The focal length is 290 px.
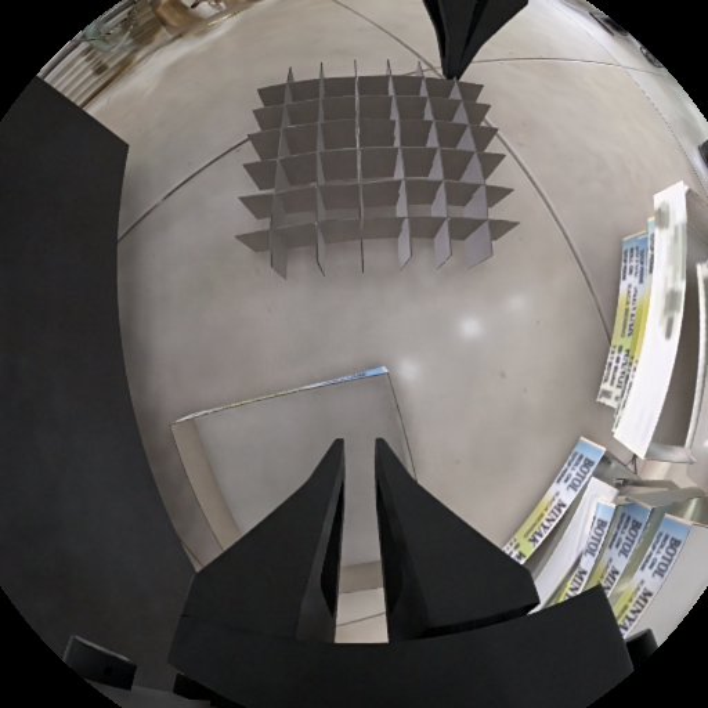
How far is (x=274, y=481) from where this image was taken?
0.182 meters

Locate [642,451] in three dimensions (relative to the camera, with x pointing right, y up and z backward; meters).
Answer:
(0.139, -0.047, -0.086)

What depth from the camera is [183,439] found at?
16.2 centimetres

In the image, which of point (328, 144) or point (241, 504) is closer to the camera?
point (328, 144)

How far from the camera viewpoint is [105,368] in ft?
0.409

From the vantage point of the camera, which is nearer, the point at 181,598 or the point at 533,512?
the point at 181,598

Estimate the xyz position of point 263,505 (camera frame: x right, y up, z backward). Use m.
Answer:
(-0.065, -0.109, -0.183)

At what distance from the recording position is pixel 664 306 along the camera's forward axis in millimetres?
85

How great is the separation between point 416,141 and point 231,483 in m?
0.251

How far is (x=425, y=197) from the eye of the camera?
0.133 metres

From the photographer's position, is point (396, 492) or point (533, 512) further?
point (533, 512)

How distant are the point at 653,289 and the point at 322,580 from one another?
0.658 ft

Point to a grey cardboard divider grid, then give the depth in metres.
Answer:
(415,114), 0.126 metres

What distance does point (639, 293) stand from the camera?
135 millimetres

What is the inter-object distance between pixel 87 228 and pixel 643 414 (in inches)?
12.53

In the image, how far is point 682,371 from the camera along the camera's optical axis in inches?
3.85

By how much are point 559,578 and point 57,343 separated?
0.340 meters

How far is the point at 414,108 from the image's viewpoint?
0.398 feet
